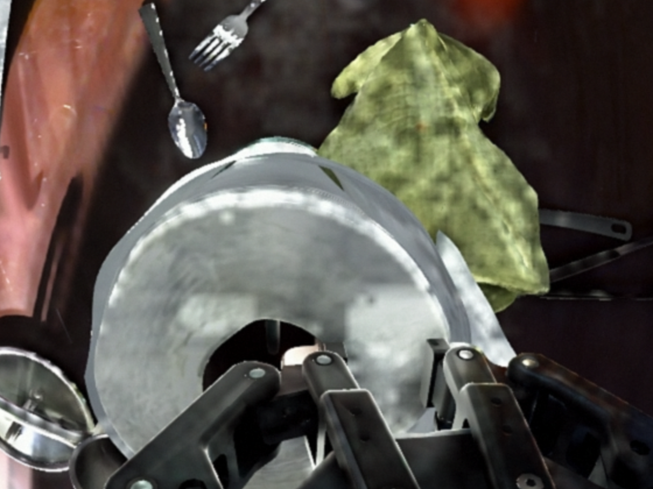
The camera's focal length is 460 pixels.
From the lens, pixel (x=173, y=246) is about 12.4 cm away.
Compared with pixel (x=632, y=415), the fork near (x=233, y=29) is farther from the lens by 29.3 cm.
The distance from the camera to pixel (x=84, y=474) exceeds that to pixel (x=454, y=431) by 32.9 cm.
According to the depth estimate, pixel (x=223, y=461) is 9.5 cm from the camera.
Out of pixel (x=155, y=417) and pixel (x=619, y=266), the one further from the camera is pixel (x=619, y=266).
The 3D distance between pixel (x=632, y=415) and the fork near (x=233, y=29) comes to 41.3 cm.
